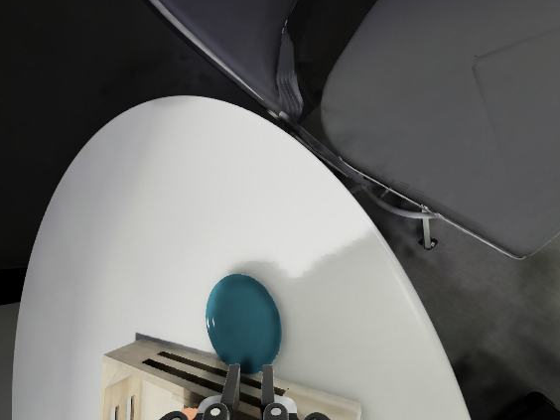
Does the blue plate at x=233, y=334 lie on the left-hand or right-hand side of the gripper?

Left, as far as I can tell.

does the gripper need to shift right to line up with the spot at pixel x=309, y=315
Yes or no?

Yes.

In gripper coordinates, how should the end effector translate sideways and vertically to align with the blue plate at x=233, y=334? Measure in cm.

Shift 2.5 centimeters left and 1.3 centimeters down.

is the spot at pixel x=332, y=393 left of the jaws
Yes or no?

No.

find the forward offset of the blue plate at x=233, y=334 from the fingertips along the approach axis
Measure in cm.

Approx. 9.8 centimeters.

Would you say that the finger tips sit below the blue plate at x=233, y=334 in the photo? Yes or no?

Yes.

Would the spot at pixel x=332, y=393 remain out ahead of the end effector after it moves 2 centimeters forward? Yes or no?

Yes.

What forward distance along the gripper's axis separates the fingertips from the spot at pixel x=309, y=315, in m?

About 0.059 meters along the axis.

